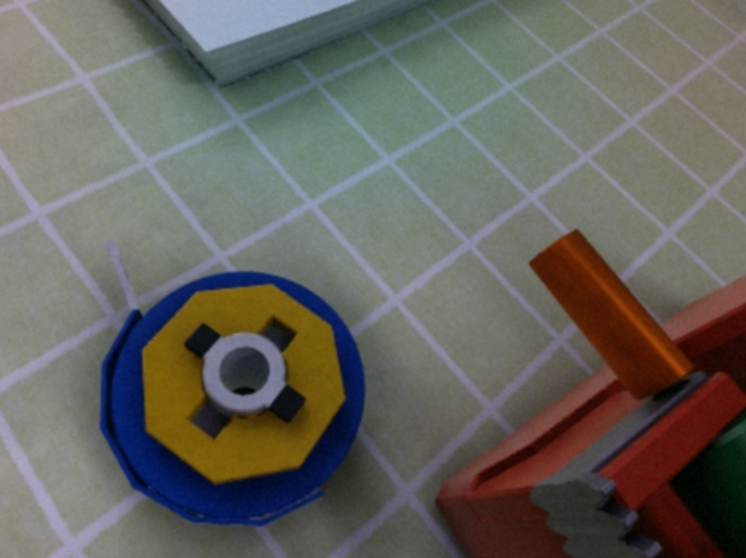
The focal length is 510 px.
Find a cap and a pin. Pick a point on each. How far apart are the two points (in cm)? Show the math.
Cap: at (320, 374), depth ≈ 12.6 cm
Pin: at (592, 313), depth ≈ 10.1 cm
Difference across the image ≈ 5.7 cm
Depth difference = 12.6 - 10.1 = 2.5 cm
Straight-line distance = sqrt(difference across the image^2 + depth difference^2) = sqrt(5.7^2 + 2.5^2) = 6.2 cm
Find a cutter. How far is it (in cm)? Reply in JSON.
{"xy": [575, 483], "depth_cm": 8.2}
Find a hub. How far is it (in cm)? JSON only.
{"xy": [249, 359], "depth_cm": 13.1}
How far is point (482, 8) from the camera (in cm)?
26.0
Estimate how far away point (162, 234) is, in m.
0.175
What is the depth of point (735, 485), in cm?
8.6
